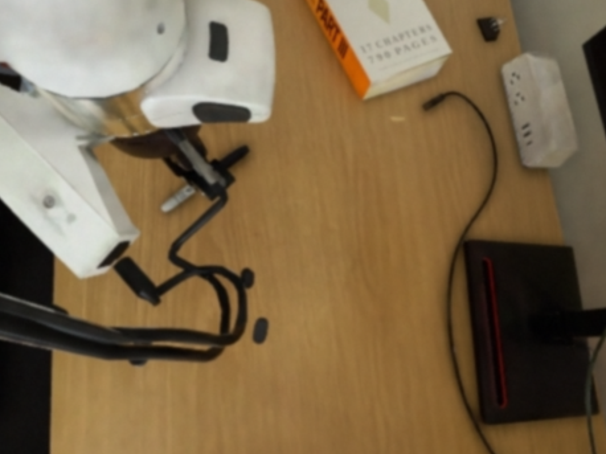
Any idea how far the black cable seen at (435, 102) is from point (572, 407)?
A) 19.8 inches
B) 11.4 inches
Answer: A) 19.8 inches
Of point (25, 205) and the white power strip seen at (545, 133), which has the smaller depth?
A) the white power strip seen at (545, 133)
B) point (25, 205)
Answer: B) point (25, 205)
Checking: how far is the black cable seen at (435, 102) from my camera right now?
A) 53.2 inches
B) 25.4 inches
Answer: B) 25.4 inches
